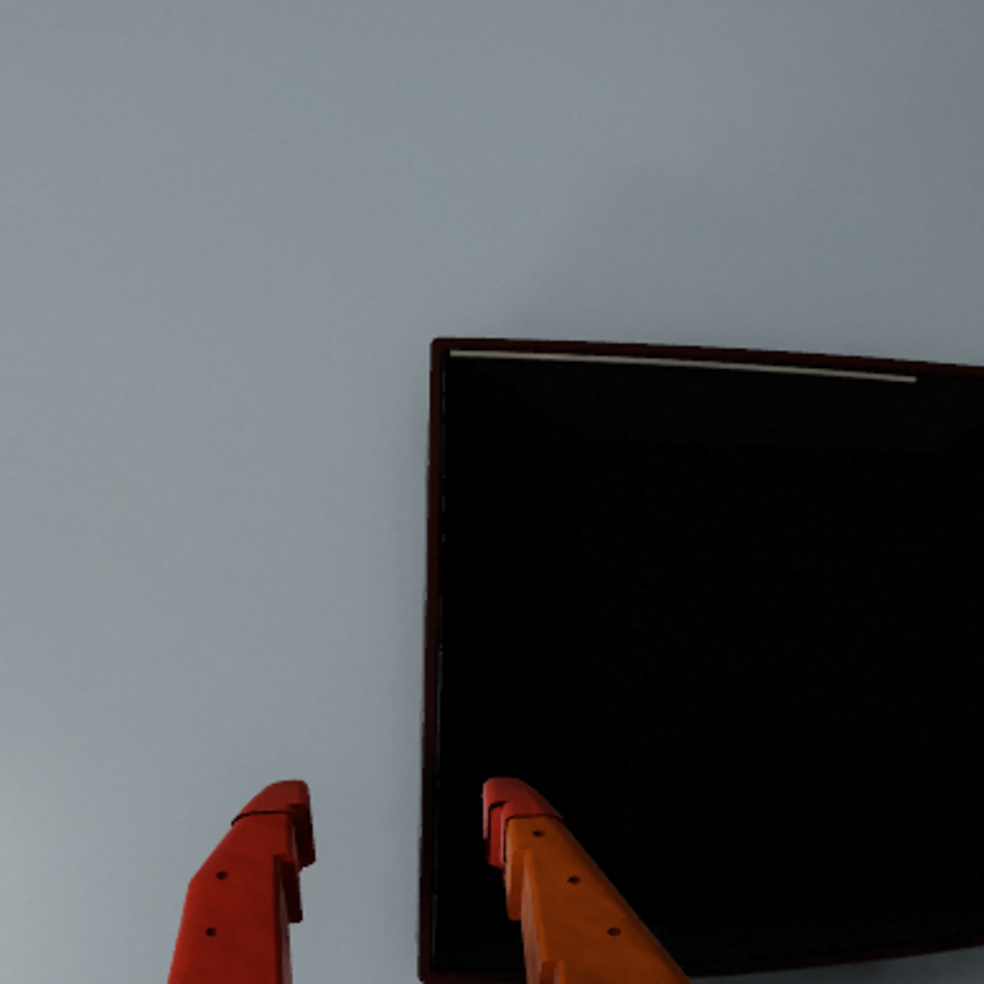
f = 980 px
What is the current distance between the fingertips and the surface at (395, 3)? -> Approximately 9.0 in.
